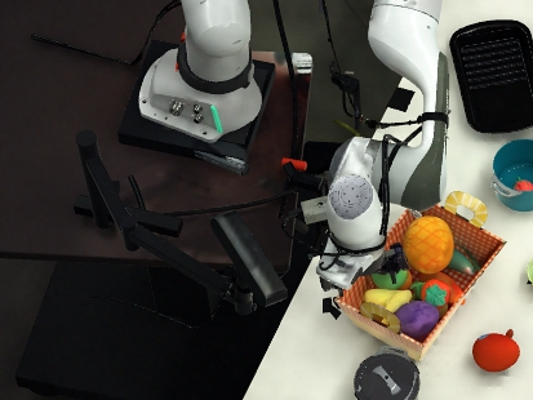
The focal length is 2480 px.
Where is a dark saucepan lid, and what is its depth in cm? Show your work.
Location: (387, 389)
Edge pixels: (353, 382), (419, 382)
Span in pixels = 419 - 353 = 66 px
True span ~ 11.1 cm
Distance = focal length * true span / span in pixels = 2480 * 11.1 / 66 = 417.1 cm
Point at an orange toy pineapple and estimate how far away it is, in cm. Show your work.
Location: (434, 248)
Edge pixels: (422, 273), (435, 216)
Span in pixels = sqrt((435 - 422)**2 + (273 - 216)**2) = 58 px
True span ~ 10.1 cm
Distance = focal length * true span / span in pixels = 2480 * 10.1 / 58 = 431.9 cm
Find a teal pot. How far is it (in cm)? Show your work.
Location: (523, 161)
Edge pixels: (518, 211), (528, 138)
Span in pixels = sqrt((528 - 518)**2 + (211 - 138)**2) = 74 px
True span ~ 13.3 cm
Distance = focal length * true span / span in pixels = 2480 * 13.3 / 74 = 445.7 cm
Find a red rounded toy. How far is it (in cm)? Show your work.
Location: (487, 356)
Edge pixels: (473, 357), (518, 346)
Span in pixels = sqrt((518 - 473)**2 + (357 - 346)**2) = 46 px
True span ~ 7.9 cm
Distance = focal length * true span / span in pixels = 2480 * 7.9 / 46 = 425.9 cm
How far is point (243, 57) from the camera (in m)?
4.368
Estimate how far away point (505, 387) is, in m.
4.254
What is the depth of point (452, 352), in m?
4.296
